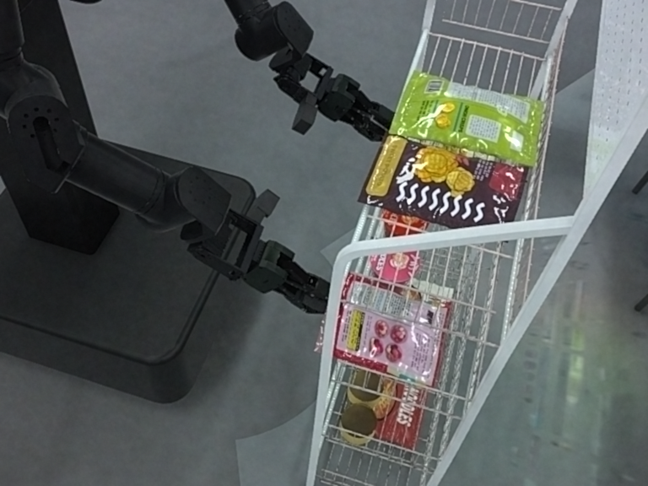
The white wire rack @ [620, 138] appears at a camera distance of 0.65 m.
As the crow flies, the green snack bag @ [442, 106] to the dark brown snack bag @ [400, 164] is 0.14 m.
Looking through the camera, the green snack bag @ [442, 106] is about 1.21 m away.
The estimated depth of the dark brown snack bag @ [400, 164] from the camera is 1.15 m.
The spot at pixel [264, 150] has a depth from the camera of 2.37 m.
